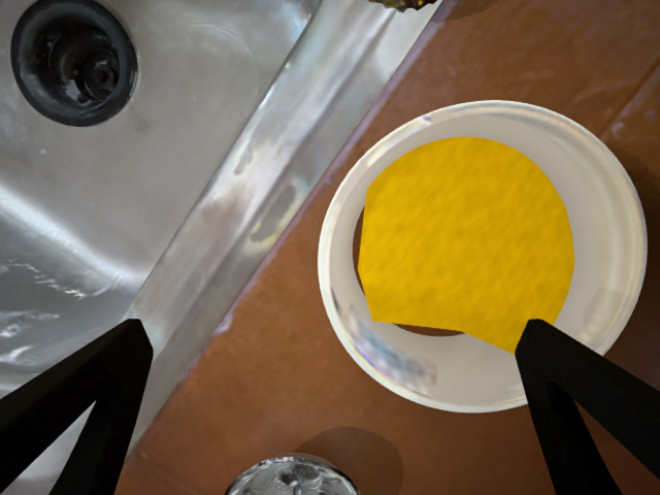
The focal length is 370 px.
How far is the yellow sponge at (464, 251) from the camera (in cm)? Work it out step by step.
Actual size ≈ 7.8 cm
Endpoints: (447, 328), (491, 140)
Size in the image = sqrt((491 - 447)^2 + (328 - 140)^2) = 193 px
Distance = focal length * actual size / size in the image = 370 * 7.8 / 193 = 15.0 cm
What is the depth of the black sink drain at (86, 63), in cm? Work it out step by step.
Actual size ≈ 11.7 cm
Endpoints: (11, 63), (137, 63)
Size in the image = 137 - 11 = 126 px
Distance = focal length * actual size / size in the image = 370 * 11.7 / 126 = 34.4 cm
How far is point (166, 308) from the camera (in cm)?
22.1
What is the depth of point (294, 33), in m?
0.331
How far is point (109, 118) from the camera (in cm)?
35.2
